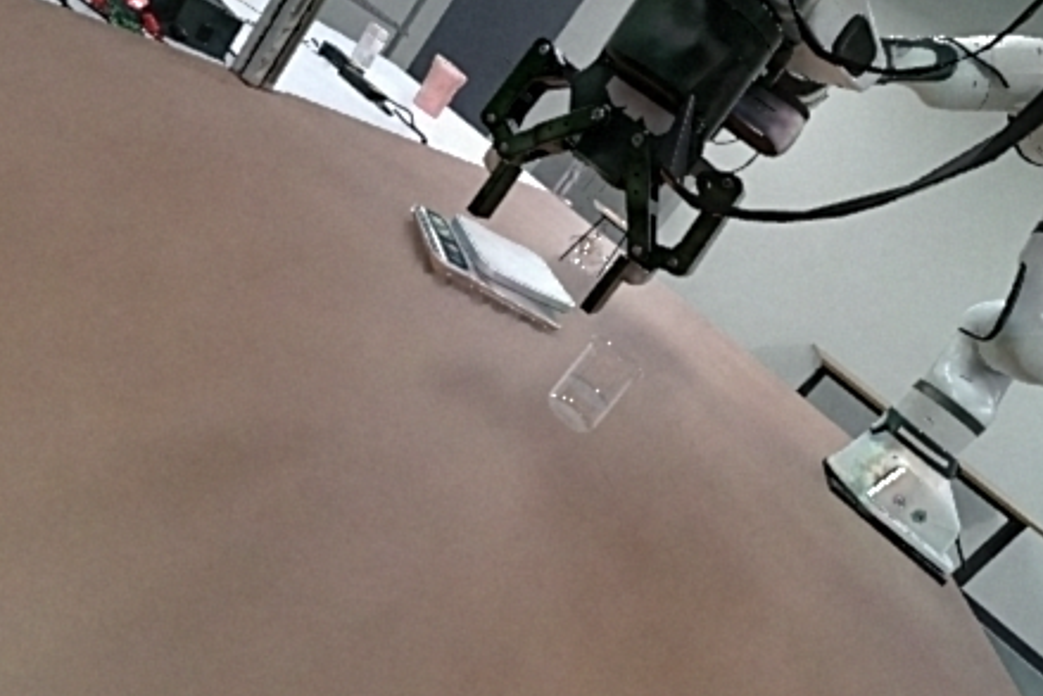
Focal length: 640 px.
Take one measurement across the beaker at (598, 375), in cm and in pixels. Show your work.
Real size ≈ 8.9 cm
Edges: (559, 417), (624, 349)
Size in the image = √((624 - 559)² + (417 - 349)²) = 94 px
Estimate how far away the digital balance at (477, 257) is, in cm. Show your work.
Real size ≈ 20.2 cm
Edges: (418, 228), (574, 306)
Size in the image = √((574 - 418)² + (306 - 228)²) = 174 px
Distance = focal length × real size / size in the image = 640 × 20.2 / 174 = 74.3 cm
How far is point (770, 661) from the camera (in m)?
0.44
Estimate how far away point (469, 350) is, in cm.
56.1
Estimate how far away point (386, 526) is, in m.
0.32
